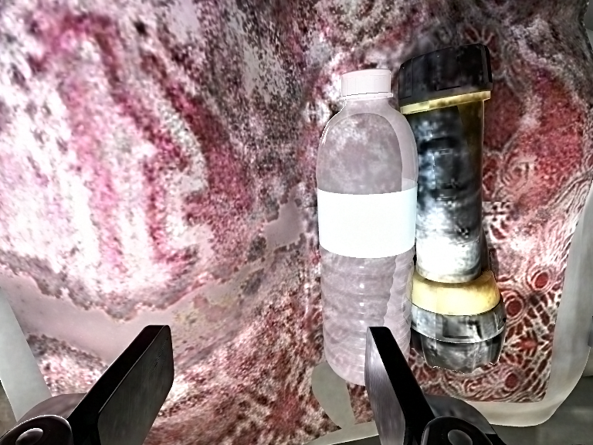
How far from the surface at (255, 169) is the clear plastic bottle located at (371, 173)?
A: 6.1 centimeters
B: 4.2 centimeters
A
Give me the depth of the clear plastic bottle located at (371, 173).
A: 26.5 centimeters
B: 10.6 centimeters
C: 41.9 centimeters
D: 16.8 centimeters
D
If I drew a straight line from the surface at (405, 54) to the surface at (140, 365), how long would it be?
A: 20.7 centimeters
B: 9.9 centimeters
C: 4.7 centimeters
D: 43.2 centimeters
A
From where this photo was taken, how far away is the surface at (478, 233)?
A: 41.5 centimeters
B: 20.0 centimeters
B
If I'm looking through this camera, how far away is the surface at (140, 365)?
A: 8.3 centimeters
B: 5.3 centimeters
A
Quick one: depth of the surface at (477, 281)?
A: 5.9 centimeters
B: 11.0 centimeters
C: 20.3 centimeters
C
